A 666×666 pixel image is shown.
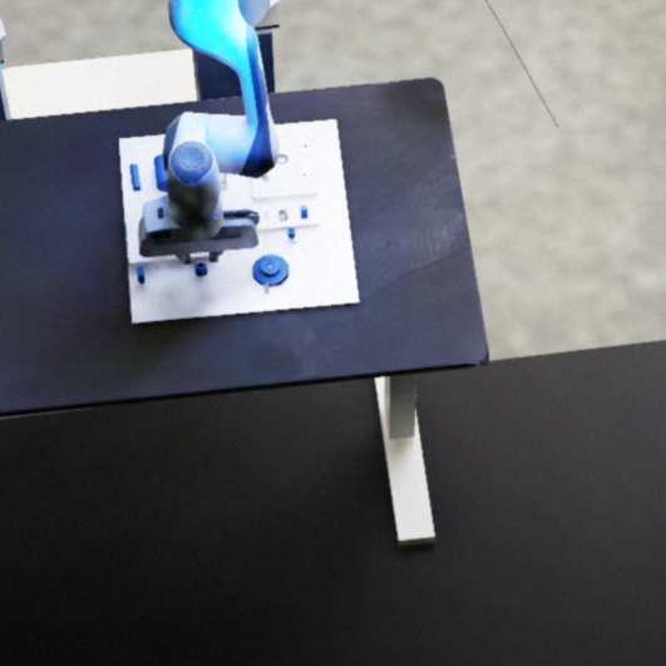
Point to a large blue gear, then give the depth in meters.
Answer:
(280, 264), 4.512 meters

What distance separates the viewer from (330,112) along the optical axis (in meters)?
4.699

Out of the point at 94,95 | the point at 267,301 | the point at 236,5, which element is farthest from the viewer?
the point at 94,95

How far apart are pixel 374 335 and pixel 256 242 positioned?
0.252 metres

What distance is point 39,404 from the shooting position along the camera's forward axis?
14.412ft

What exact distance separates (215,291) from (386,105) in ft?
1.610

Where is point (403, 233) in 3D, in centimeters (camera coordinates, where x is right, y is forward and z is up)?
(12.1, 456.1, 17.0)

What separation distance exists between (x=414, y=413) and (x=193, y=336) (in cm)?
75.7

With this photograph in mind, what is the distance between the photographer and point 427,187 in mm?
4611

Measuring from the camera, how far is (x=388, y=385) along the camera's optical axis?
5.034 meters

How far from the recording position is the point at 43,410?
4.408 meters

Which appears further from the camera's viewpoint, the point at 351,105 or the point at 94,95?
the point at 94,95

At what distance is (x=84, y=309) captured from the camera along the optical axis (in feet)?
14.729

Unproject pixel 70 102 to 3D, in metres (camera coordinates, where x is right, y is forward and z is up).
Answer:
(-0.530, 5.364, 0.467)

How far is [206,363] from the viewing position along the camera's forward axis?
443.0cm

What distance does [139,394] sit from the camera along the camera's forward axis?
14.436ft

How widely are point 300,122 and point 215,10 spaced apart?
0.544 metres

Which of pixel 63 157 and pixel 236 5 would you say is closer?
pixel 236 5
